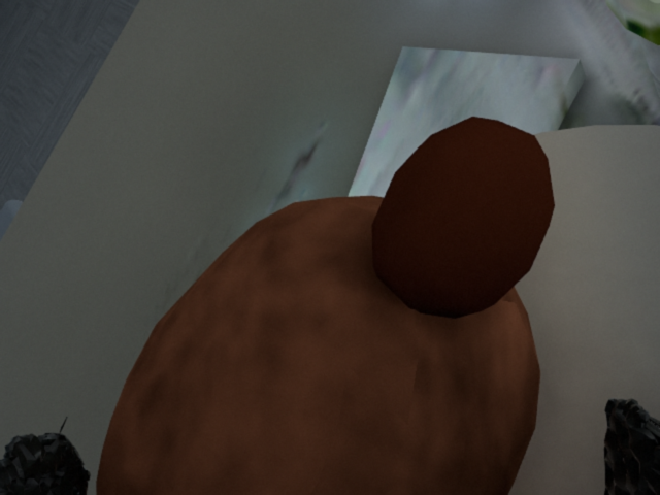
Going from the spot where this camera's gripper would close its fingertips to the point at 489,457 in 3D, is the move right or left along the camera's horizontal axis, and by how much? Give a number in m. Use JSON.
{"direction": "right", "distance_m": 0.024}

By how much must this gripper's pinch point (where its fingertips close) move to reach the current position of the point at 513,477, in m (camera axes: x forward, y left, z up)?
(0.005, -0.032, -0.007)

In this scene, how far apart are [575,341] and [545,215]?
67 millimetres

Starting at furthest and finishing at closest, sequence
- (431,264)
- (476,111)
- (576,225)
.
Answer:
(476,111), (576,225), (431,264)

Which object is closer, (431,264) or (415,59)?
(431,264)

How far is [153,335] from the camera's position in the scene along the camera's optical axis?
0.10m

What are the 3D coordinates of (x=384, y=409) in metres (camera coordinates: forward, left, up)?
(0.072, -0.007, -0.021)

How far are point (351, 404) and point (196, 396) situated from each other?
0.075 ft

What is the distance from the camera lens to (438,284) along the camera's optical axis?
0.07 meters

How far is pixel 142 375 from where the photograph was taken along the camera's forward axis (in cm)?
8.9

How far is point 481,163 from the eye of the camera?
67mm

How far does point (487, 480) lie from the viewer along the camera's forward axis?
0.279 ft

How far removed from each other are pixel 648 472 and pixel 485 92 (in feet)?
0.87

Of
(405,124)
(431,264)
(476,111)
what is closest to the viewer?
(431,264)

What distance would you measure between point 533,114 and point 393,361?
25.4 centimetres

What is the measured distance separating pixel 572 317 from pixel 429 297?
0.07 meters

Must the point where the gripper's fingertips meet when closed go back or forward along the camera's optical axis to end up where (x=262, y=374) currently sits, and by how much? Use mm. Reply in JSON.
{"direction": "back", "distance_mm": 21}

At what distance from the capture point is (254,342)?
0.08 metres

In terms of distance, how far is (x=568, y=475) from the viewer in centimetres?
12.4

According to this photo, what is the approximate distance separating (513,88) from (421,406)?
0.875 feet

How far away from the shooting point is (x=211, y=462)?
0.07 m

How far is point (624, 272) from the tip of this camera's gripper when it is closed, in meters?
0.08

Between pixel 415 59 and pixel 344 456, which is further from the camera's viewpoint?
pixel 415 59

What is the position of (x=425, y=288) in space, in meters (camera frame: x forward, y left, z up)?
(0.072, -0.012, -0.005)

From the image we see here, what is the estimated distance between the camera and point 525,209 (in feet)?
0.23

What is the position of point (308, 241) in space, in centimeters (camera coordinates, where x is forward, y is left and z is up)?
(8.0, 0.3, 0.1)

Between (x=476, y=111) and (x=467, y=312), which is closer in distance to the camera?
(x=467, y=312)
